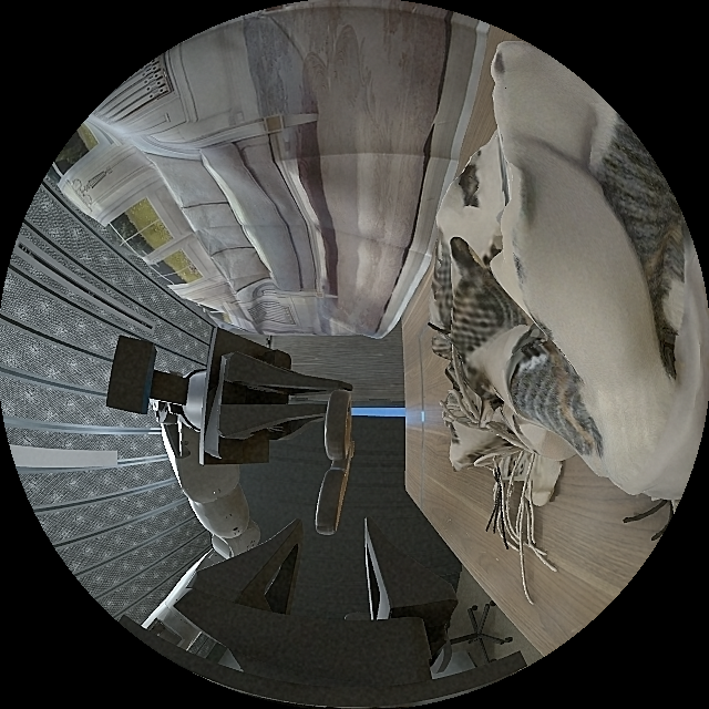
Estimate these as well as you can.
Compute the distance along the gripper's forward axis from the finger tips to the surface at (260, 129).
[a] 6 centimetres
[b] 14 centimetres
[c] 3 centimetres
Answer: b
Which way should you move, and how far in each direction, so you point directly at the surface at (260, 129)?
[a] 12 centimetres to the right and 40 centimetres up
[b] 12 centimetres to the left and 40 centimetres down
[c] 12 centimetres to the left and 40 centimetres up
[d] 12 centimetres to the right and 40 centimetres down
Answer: c
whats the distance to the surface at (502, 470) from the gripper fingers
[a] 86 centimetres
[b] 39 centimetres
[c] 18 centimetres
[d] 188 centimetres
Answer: c
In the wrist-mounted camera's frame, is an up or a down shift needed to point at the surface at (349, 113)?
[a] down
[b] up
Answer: b
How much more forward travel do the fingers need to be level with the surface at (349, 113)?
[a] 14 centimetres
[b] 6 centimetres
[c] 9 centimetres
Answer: a
